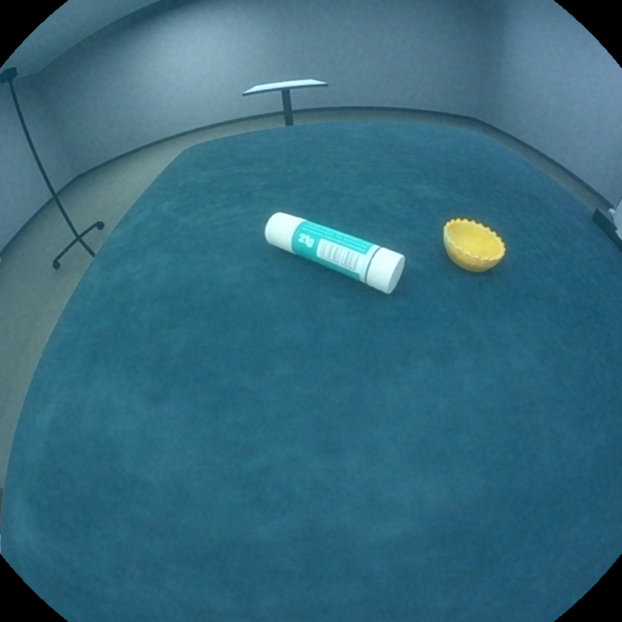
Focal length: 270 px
Seen from the camera, the yellow fluted cup seen at 478,245 lies at a depth of 16.5 centimetres.
Measured from the camera, the point at 279,297 is 16.2 centimetres away.
For the point at 334,409 versus the point at 263,517, closer to the camera is the point at 263,517.
The range from the camera to the point at 560,487 is 7.1 centimetres.
The image puts the point at 101,410 at a depth of 11.8 centimetres.
The distance between the lens and the point at 350,247 is 15.1 centimetres.
